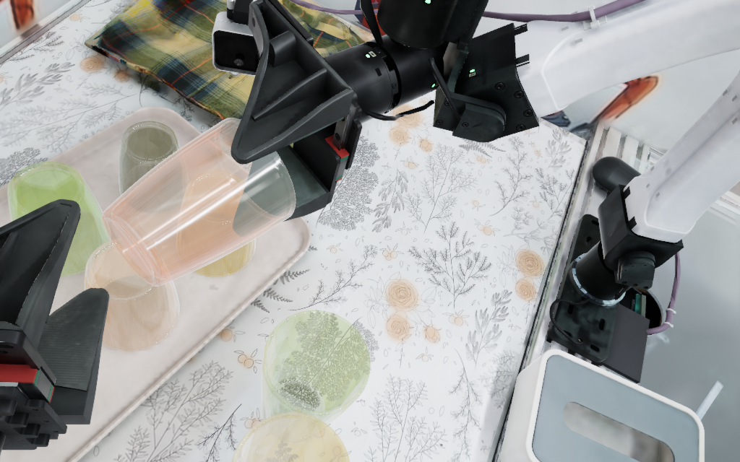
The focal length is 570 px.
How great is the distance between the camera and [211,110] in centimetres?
68.9

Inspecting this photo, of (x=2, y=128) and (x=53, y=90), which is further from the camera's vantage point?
(x=53, y=90)

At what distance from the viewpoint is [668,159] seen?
0.536 metres

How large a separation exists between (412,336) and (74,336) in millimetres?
363

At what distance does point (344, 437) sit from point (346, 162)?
282mm

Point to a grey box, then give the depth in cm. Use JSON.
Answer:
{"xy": [518, 437], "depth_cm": 54.9}

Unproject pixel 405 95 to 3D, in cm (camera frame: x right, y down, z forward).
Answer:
(2.8, -10.7, 45.3)

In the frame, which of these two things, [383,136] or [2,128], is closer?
[2,128]

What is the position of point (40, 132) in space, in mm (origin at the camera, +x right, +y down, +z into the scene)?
(-375, -112, 651)

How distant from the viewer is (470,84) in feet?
1.474

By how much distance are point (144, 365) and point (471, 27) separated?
0.418 metres

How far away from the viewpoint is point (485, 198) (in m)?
0.762

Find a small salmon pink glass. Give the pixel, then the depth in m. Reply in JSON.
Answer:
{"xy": [158, 218], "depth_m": 0.319}

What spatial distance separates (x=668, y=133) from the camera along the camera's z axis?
34.50 inches

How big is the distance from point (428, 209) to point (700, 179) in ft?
1.020

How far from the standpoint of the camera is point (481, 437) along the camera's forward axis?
1.926 ft

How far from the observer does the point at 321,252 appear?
657mm

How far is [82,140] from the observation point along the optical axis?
2.162ft
